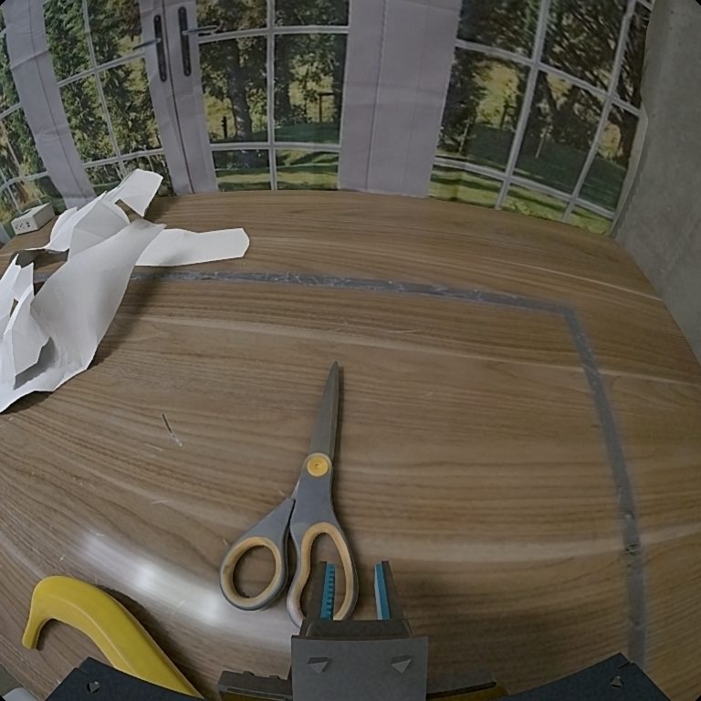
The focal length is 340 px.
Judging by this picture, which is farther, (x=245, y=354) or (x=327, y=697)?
(x=245, y=354)

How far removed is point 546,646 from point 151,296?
49.7 cm

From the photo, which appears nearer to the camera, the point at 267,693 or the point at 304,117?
the point at 267,693

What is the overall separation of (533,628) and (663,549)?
0.139 metres

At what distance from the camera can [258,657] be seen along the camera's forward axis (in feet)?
0.449

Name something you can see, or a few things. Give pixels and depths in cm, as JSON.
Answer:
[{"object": "yellow toy banana", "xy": [78, 601], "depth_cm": 11.7}, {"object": "small white box", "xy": [35, 214], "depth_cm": 54.1}, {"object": "crumpled white paper", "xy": [88, 298], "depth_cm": 27.3}]

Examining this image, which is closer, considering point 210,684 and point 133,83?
point 210,684

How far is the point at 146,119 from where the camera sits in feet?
1.425

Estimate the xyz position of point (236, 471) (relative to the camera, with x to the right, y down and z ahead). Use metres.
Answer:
(-0.081, 0.086, 0.222)

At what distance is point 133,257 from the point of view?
1.072ft

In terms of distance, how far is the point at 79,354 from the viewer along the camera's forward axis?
275mm

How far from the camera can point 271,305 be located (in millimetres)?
339

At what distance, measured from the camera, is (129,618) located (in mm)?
126

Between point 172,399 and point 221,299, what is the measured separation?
0.426 ft

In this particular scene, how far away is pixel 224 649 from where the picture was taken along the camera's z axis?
13.8cm

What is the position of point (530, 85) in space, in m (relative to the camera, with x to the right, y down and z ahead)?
(0.269, -0.395, 0.345)

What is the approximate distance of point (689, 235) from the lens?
0.298 meters

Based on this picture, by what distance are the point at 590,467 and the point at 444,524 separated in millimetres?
135
